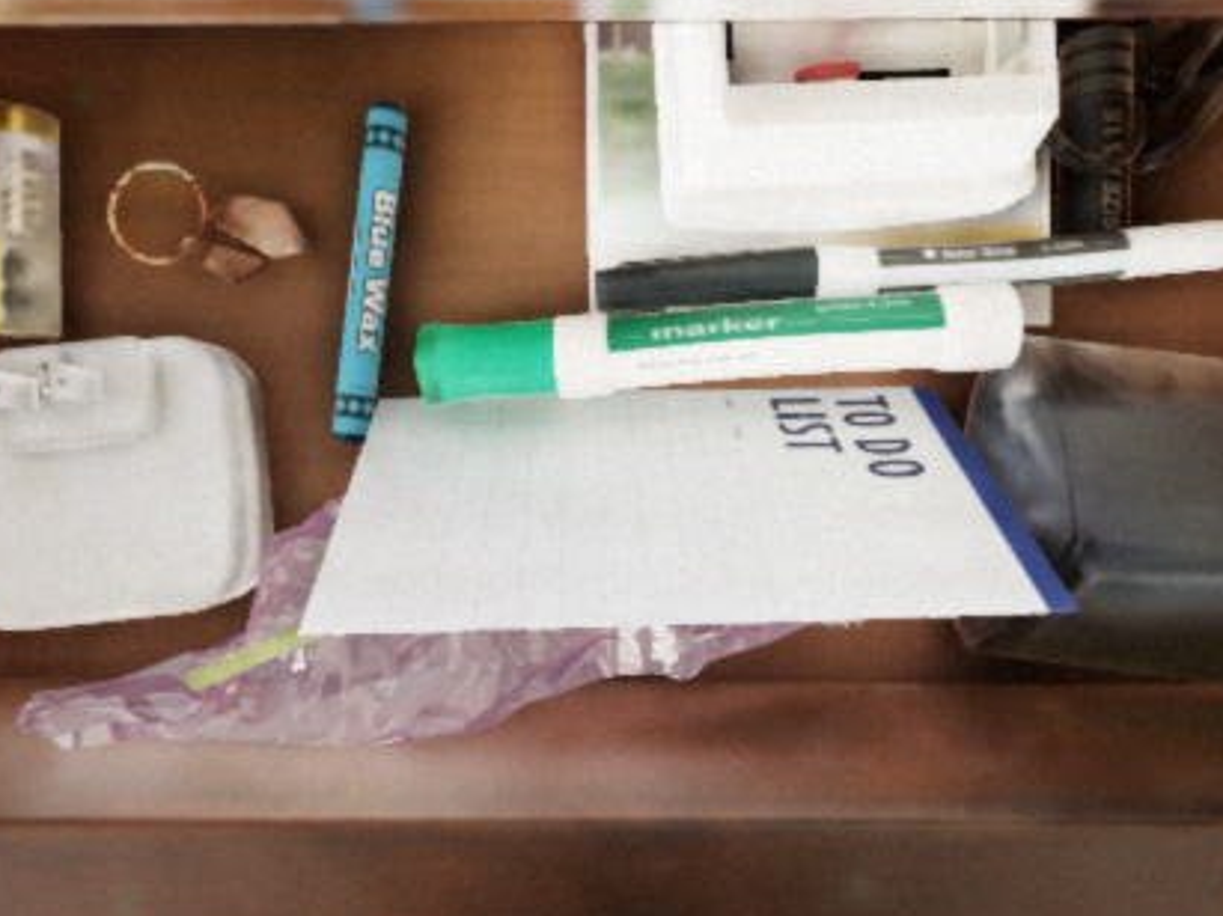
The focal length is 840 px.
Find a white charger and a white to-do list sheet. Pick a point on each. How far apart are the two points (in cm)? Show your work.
White charger: at (162, 507), depth ≈ 17.2 cm
White to-do list sheet: at (897, 483), depth ≈ 16.2 cm
Difference in the image plane ≈ 14.7 cm
Depth difference = 17.2 - 16.2 = 1.0 cm
Distance = √(difference in the image plane² + depth difference²) = √(14.7² + 1.0²) = 14.7 cm
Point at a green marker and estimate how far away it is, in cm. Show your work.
Position in the image: (977, 316)
Edges: (553, 359), (1023, 323)
Size in the image = √((1023 - 553)² + (359 - 323)²) = 471 px
Physical size ≈ 9.2 cm
Distance from the camera = focal length · physical size / size in the image = 840 · 9.2 / 471 = 16.4 cm
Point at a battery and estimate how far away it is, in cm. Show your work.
Position in the image: (28, 218)
Edges: (19, 104), (23, 338)
Size in the image = √((23 - 19)² + (338 - 104)²) = 234 px
Physical size ≈ 5.0 cm
Distance from the camera = focal length · physical size / size in the image = 840 · 5.0 / 234 = 17.9 cm
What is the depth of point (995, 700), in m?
0.176
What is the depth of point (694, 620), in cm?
13.5
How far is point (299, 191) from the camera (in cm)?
19.2
